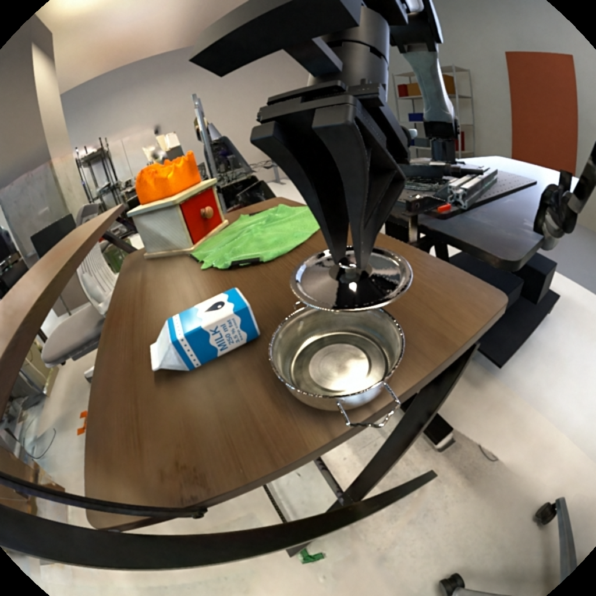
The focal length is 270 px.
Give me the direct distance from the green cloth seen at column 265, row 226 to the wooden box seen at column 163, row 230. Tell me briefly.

Just about 202 millimetres.

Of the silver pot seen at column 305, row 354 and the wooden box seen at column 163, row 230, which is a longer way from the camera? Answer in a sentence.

The more distant is the wooden box.

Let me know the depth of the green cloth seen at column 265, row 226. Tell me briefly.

Maybe 506 millimetres.

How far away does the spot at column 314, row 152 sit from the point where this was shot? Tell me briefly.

About 158 millimetres from the camera.

